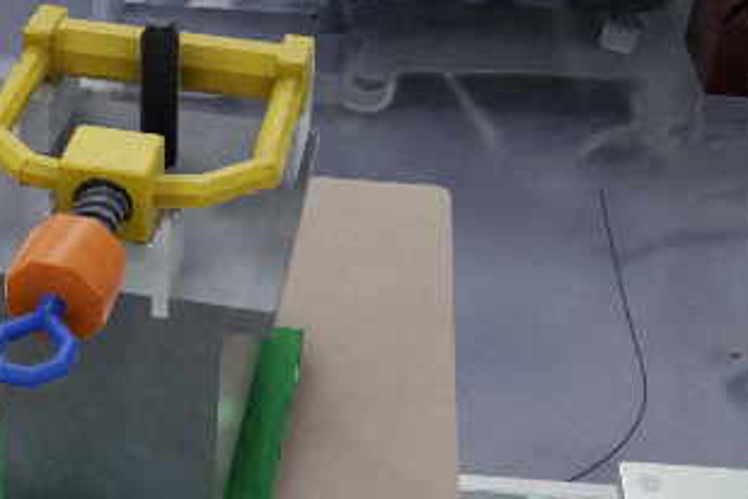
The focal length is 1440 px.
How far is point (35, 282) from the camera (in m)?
0.365
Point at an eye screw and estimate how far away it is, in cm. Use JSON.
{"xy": [61, 306], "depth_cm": 36.5}
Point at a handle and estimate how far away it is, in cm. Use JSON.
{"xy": [64, 54], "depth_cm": 47.3}
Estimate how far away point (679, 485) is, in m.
0.657
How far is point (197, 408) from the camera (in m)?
0.438
